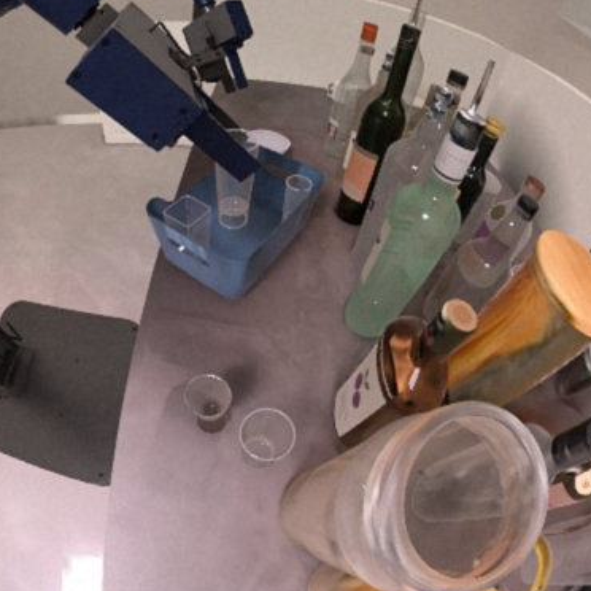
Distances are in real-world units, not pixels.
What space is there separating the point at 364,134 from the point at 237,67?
0.330 m

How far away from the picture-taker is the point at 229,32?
0.501 metres

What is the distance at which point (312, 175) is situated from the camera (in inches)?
20.16

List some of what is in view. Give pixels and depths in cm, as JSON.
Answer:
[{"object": "large clear glass jar", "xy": [434, 494], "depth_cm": 23.1}, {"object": "green glass bottle", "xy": [413, 223], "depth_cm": 30.2}]

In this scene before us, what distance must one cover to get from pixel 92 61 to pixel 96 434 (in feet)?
2.964

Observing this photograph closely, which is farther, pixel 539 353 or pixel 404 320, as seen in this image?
pixel 404 320

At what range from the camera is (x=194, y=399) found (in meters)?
0.316

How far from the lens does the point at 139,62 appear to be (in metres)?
0.148

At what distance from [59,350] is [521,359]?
3.599 ft

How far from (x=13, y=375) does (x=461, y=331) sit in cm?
111.1

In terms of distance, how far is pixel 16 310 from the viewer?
88.4cm

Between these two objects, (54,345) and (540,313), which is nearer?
(540,313)

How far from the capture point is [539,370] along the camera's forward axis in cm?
23.0

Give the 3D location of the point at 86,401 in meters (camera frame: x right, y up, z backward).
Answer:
(-0.570, -0.313, -0.798)

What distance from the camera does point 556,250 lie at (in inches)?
8.37

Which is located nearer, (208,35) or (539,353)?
(539,353)

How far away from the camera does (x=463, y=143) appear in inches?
9.64

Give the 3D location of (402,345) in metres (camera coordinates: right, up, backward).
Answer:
(0.084, -0.040, -0.258)
